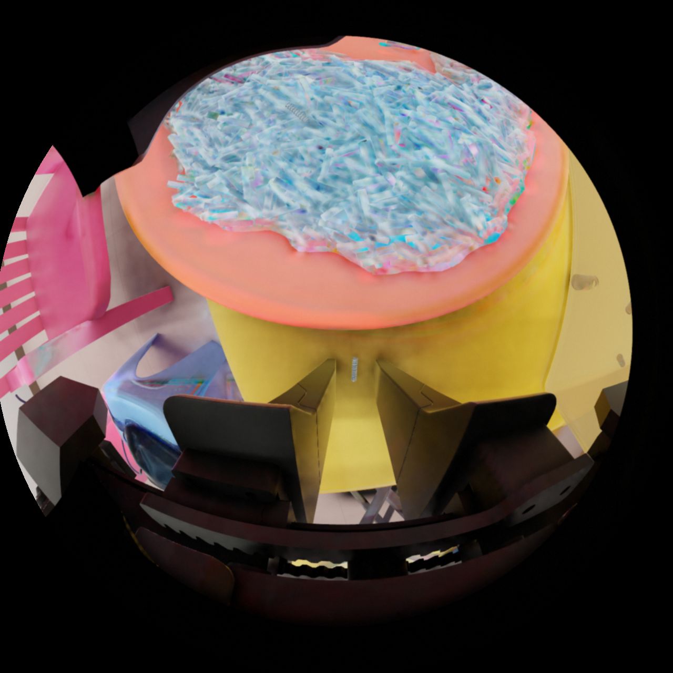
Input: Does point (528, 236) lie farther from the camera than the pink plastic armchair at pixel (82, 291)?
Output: no
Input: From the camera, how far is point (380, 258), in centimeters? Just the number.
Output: 7.3
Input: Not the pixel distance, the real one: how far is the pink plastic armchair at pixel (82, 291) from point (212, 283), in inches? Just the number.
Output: 19.7
